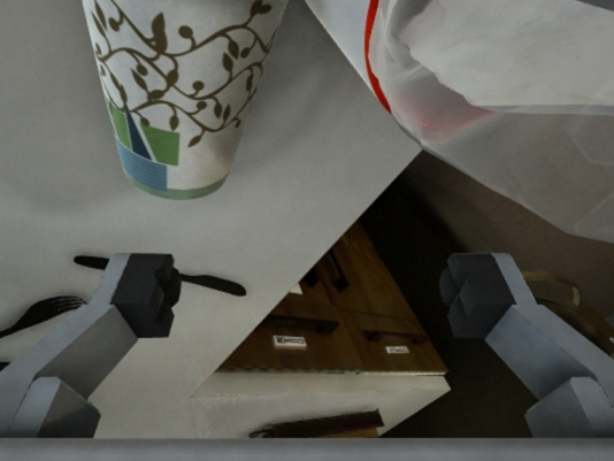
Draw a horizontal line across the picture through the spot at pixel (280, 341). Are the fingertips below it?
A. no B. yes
A
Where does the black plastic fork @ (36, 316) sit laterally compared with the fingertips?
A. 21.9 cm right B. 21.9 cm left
B
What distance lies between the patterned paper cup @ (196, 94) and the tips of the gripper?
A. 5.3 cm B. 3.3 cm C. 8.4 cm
C
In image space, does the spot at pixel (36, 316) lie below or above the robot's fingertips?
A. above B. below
B
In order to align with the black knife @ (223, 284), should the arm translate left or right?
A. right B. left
B
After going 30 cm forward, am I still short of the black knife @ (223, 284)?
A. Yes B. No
B
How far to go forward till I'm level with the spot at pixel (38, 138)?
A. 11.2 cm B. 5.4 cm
A
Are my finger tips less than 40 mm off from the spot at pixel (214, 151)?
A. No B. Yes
A
